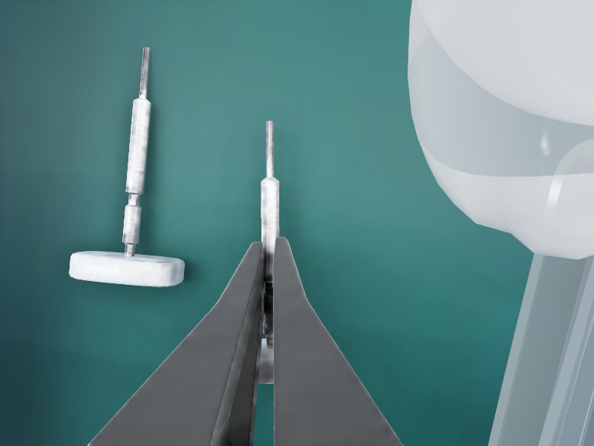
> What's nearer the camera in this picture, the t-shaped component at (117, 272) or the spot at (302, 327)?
The spot at (302, 327)
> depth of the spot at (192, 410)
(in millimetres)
72 millimetres
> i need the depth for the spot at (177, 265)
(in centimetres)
14.3 centimetres
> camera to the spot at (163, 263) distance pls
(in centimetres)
13.9 centimetres
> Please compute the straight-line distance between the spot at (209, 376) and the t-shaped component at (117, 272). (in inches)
2.9 inches
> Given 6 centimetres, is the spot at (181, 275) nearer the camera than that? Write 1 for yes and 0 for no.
0
